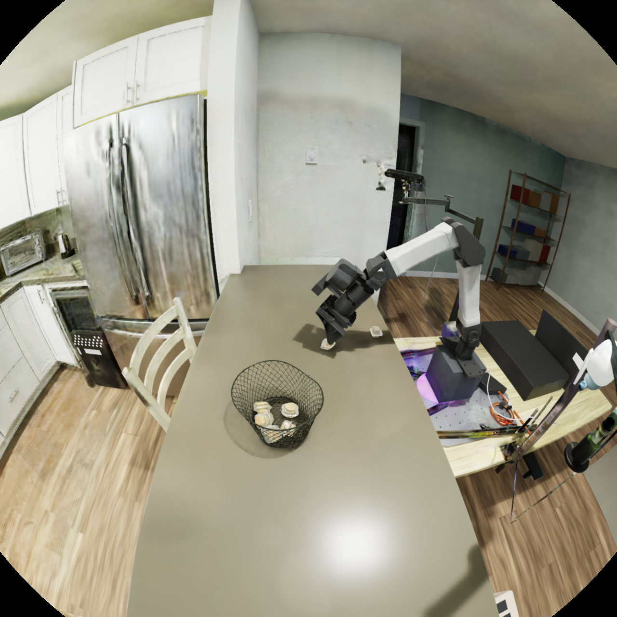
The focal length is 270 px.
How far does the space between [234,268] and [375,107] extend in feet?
4.66

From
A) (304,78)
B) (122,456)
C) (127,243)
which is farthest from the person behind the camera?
(304,78)

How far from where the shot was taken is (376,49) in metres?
1.19

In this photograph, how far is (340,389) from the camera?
684 millimetres

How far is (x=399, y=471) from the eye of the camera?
1.558 feet

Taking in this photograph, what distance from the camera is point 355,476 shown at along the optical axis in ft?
1.55

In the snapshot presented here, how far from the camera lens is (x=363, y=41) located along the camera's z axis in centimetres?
116.1

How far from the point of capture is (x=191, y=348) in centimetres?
107.6

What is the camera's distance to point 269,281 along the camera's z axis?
1231 millimetres

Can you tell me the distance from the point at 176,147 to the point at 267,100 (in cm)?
88.5

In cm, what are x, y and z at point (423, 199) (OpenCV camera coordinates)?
(50.3, -47.5, 104.0)

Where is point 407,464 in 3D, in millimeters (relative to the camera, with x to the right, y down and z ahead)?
(212, 335, 488)

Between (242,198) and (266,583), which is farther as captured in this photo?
(242,198)

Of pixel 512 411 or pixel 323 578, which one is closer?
pixel 323 578

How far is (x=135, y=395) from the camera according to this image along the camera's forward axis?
166.3 centimetres

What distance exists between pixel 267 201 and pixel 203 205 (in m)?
0.78

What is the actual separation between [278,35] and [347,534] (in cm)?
235.6

